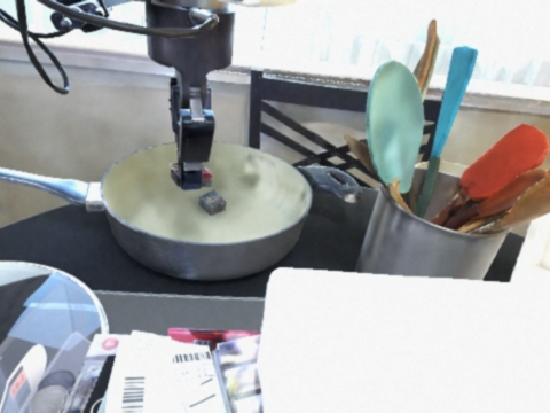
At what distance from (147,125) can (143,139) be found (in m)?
0.038

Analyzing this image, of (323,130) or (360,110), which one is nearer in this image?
(360,110)

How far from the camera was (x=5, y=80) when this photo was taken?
0.867 m

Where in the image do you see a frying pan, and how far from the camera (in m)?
(272, 225), 0.571 m

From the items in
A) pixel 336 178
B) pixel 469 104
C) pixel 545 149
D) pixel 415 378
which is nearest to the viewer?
pixel 415 378

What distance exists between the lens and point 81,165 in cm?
99.0

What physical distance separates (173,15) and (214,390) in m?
0.267

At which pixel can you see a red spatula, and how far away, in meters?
(480, 180), 0.403 meters

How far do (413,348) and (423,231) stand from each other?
0.162 meters

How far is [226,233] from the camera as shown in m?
0.541

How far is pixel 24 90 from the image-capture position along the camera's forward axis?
2.891ft

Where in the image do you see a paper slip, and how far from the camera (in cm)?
[196, 378], 21.1 cm

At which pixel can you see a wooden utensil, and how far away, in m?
(549, 191), 0.260 m

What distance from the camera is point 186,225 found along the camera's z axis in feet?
1.790

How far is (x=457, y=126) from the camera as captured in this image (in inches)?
40.33

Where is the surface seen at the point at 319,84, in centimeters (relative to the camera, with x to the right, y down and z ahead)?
(10.2, -27.9, 88.8)

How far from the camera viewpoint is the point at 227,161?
0.647 m

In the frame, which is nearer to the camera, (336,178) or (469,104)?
(336,178)

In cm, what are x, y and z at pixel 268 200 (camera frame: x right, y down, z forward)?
(-1.0, -1.0, 62.5)

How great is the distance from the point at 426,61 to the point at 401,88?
0.342ft

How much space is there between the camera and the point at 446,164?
0.625 meters
